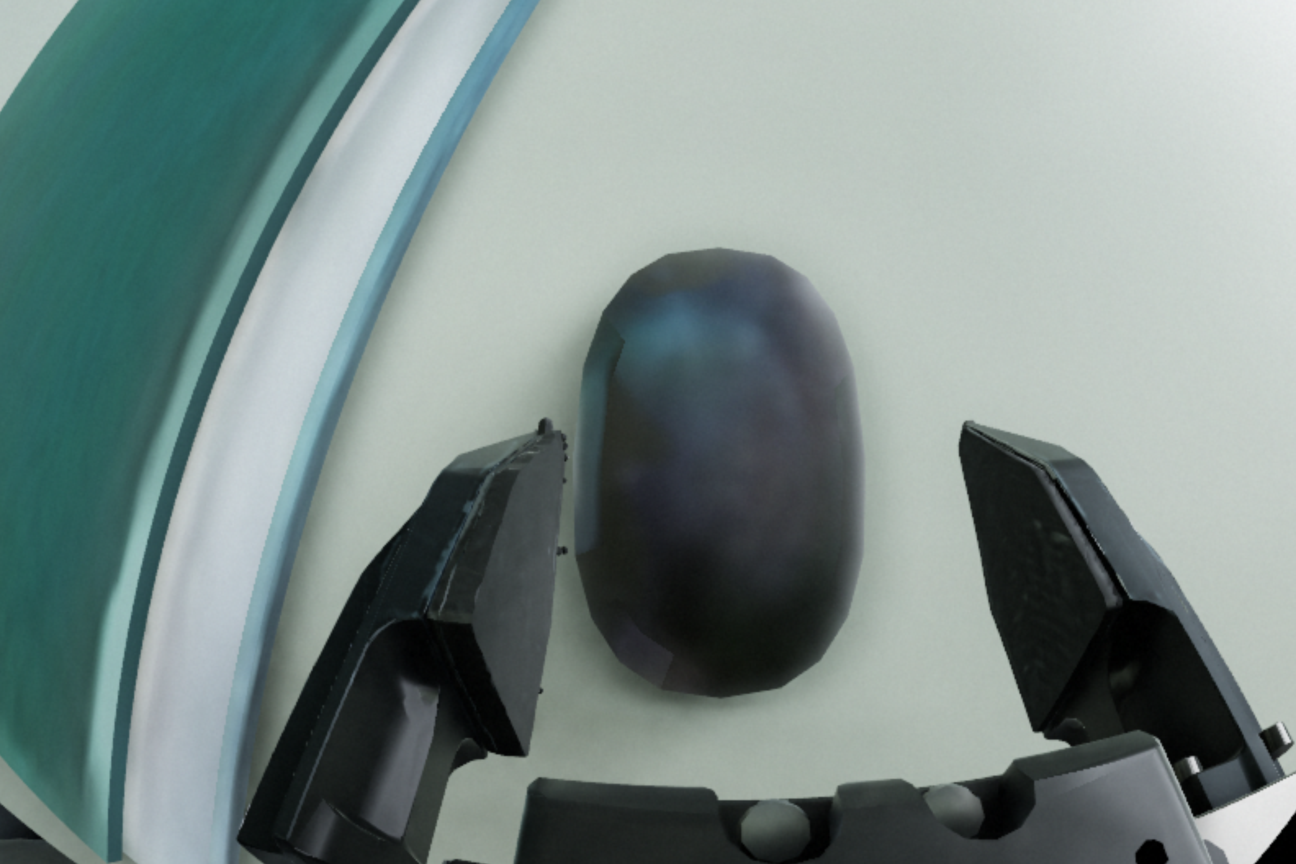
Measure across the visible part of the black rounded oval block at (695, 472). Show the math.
Actual span ≈ 6.1 cm
Opposite edges: (573, 472), (865, 472)
Apparent span = 865 − 573 = 292 px
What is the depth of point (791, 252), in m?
0.174
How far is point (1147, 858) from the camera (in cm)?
2.0
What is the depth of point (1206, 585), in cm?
14.3
